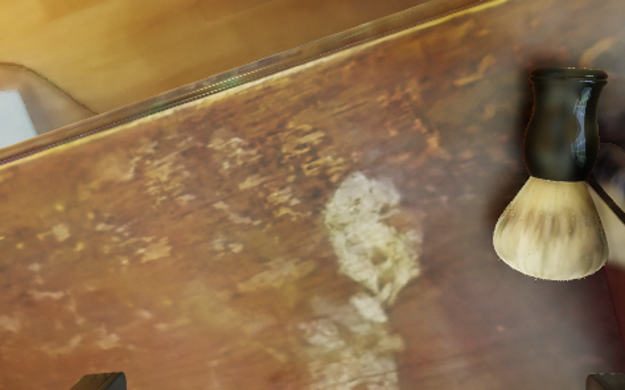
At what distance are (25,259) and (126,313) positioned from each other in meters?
0.073

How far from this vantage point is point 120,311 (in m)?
0.396

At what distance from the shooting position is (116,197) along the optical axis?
37.4 cm

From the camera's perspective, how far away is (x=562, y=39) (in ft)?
0.976

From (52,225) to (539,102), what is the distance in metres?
0.298

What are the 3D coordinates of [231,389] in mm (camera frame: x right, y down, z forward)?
(-52, 126, 396)

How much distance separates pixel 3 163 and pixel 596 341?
0.371 m

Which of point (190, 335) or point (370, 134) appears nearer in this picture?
point (370, 134)

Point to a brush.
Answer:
(554,245)

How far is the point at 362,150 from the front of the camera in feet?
1.098

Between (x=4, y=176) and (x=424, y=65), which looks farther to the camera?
(x=4, y=176)

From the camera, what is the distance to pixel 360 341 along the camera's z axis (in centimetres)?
36.8

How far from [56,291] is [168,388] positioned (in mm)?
96

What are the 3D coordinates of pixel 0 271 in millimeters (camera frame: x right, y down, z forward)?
(-200, 49, 406)

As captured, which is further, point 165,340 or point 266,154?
point 165,340

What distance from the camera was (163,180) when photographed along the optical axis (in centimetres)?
36.5

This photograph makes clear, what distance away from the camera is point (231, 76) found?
0.343 meters

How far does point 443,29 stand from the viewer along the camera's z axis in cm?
30.9
